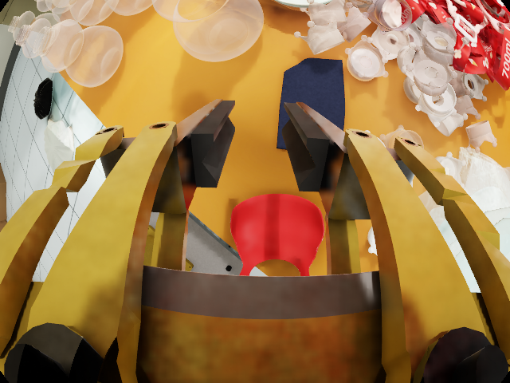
How much more must the gripper move forward for its fingers to be level with the cap near (433, 40)? In meters, please. Leave out the unit.
0.046

What forward distance along the gripper's pointing direction separates the fingertips from the white cap near (364, 58)? In meters, please. Leave out the unit.
0.107

How much lateral travel brings the tool tip in line with the cap near (433, 40)? In meters, please. Leave out the unit. Count right as positive.
0.165

